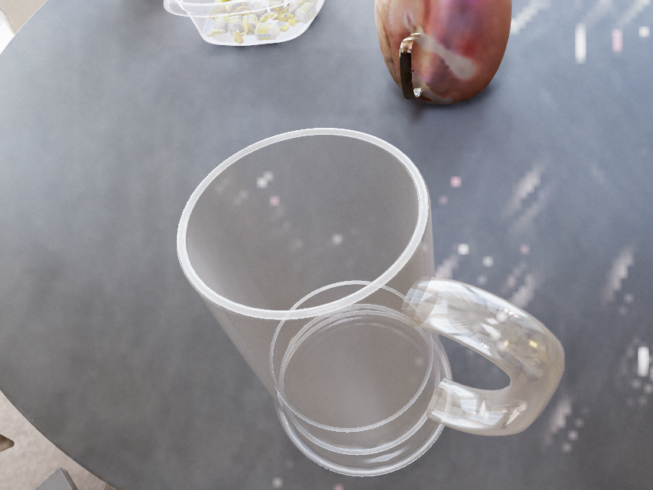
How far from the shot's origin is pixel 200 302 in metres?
0.36

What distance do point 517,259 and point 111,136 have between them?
1.219 feet

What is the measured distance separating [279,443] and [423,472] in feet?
0.25

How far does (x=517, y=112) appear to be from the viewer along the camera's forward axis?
0.42 m

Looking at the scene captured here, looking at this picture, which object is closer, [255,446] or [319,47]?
[255,446]

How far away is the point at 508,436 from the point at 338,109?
0.956 feet

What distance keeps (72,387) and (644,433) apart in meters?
0.32

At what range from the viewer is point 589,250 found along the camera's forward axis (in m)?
0.33

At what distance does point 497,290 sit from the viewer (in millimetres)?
326

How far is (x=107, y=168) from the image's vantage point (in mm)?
468

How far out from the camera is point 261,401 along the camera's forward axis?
0.31 meters

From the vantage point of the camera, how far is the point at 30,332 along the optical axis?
37.1cm

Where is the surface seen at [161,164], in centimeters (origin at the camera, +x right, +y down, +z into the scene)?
(-14.0, -6.8, 45.7)

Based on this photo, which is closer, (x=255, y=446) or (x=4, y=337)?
(x=255, y=446)

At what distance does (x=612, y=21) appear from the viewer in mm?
463

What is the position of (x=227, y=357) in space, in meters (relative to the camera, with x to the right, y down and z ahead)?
(-0.061, 0.069, 0.330)

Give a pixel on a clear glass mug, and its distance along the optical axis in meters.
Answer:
[324, 226], 0.255 meters

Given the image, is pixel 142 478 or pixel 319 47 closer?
pixel 142 478
